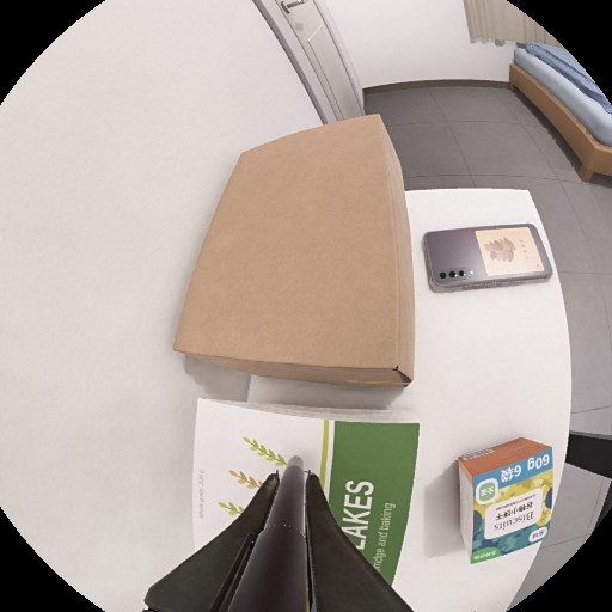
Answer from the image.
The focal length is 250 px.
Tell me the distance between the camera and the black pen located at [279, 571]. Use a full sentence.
Looking through the camera, the black pen located at [279, 571] is about 0.023 metres away.
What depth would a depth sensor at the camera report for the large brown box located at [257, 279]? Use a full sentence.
In camera coordinates, the large brown box located at [257, 279] has a depth of 0.182 metres.
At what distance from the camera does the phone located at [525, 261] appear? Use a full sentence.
The phone located at [525, 261] appears at a camera distance of 0.215 metres.
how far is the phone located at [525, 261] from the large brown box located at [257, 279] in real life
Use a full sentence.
The estimated distance from the phone located at [525, 261] to the large brown box located at [257, 279] is 0.298 metres.
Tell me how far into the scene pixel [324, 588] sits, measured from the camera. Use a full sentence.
Pixel [324, 588] lies at roughly 0.029 metres from the camera.
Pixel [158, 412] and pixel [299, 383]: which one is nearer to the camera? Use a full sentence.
Of the two, pixel [158, 412] and pixel [299, 383], the one nearest the camera is pixel [158, 412].
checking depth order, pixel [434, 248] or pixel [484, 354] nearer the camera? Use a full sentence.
Of pixel [434, 248] and pixel [484, 354], the shallower in depth is pixel [484, 354].
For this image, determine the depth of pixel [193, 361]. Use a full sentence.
The scene depth at pixel [193, 361] is 0.238 metres.
